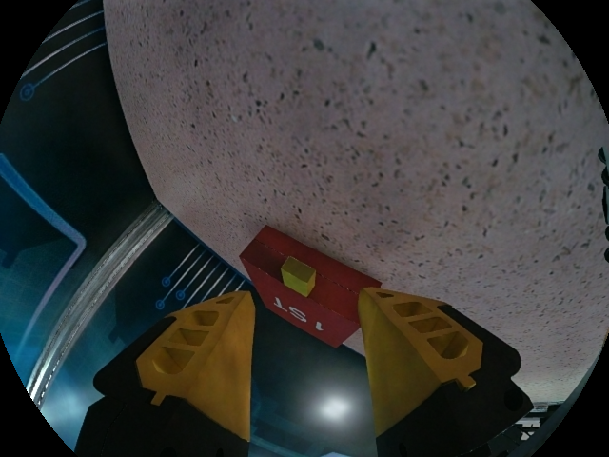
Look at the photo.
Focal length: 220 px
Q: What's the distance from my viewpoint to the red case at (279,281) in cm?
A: 12.7cm from the camera.
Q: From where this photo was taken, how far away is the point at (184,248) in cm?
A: Close to 37.0cm.
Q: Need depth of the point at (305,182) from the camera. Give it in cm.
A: It's about 10.0cm away.
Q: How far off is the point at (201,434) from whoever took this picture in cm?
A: I'd say 3.0cm.
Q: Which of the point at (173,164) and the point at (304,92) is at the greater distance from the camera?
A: Farther: the point at (173,164)
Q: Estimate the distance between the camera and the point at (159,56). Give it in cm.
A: That's 8.1cm.
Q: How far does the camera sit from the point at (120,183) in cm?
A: Roughly 24.8cm from the viewpoint.
